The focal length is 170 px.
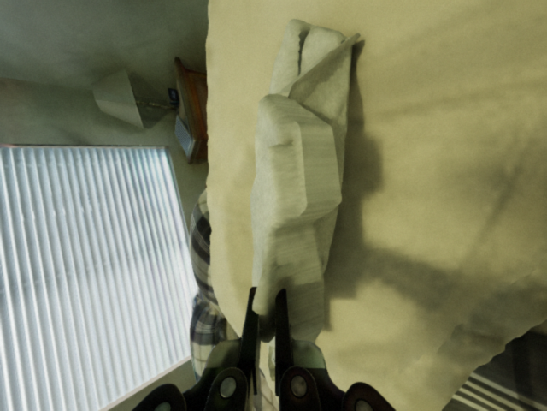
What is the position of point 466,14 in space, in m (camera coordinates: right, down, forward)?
(0.107, -0.105, 0.095)

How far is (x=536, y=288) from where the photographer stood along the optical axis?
9.4 cm

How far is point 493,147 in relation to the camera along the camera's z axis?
0.375 ft

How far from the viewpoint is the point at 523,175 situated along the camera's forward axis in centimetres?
10.4

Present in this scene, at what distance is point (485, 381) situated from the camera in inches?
6.57

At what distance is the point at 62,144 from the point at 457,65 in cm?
198.7

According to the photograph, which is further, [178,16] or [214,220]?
[178,16]

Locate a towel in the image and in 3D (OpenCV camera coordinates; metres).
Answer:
(302, 110), at (0.018, -0.057, 0.103)

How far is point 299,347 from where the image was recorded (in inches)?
2.73

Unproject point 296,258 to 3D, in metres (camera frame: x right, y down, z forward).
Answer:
(0.013, 0.030, 0.099)

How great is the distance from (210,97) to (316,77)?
27.7 cm

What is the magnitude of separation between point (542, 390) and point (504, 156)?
0.196m

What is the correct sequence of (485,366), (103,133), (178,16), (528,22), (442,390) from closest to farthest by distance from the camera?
1. (528,22)
2. (442,390)
3. (485,366)
4. (178,16)
5. (103,133)

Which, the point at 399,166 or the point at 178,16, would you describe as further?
the point at 178,16

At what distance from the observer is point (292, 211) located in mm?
88

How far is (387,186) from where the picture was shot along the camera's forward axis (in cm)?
16.0

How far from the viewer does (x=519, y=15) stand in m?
0.086

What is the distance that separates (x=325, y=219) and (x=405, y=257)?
0.073 m
